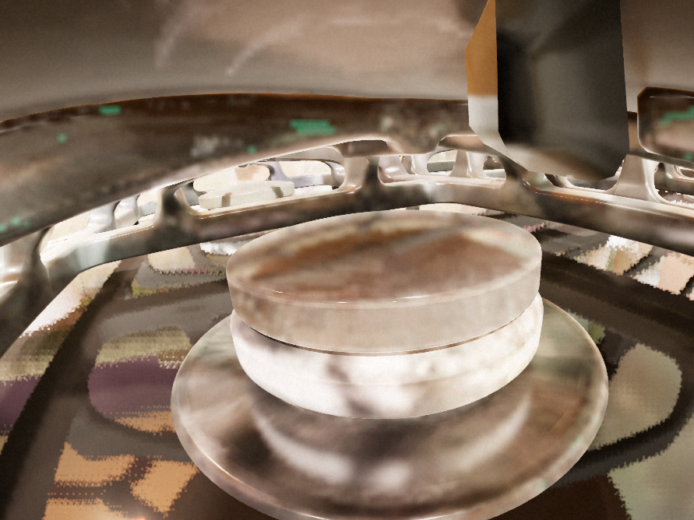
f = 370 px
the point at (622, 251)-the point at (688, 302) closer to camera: The point at (688, 302)
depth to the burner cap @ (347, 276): 2.1 inches
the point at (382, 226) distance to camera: 2.8 inches
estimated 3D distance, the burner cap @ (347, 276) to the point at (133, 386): 2.4 inches
